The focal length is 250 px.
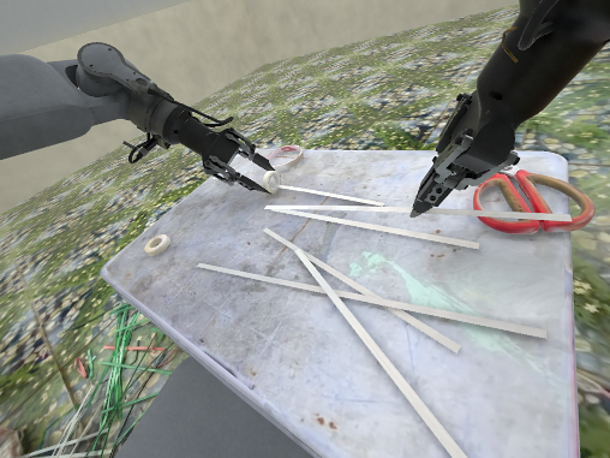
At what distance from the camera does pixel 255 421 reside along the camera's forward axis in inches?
16.67

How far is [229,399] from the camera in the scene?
45.9 cm

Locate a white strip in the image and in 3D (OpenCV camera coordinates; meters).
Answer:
(472, 213), at (0.172, -0.016, 0.259)

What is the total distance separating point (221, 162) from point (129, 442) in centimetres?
53.0

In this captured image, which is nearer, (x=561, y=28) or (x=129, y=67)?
(x=561, y=28)

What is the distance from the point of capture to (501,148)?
16.9 centimetres

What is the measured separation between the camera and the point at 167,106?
407mm

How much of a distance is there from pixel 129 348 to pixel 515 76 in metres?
1.240

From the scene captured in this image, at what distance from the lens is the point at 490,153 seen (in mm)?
171

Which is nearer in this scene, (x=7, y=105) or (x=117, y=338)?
(x=7, y=105)

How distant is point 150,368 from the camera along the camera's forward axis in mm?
851

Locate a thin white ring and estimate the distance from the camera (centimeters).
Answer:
(277,170), 53.2 centimeters

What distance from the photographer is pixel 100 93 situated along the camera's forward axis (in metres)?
0.378

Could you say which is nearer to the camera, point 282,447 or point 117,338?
point 282,447

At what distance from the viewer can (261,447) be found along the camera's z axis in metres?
0.395

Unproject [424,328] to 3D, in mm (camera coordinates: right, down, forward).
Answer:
(108, 90, 229)

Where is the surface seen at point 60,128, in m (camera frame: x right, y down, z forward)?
(-0.337, -0.139, 0.347)

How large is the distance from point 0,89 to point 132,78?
5.56 inches

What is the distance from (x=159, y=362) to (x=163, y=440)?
0.498 meters
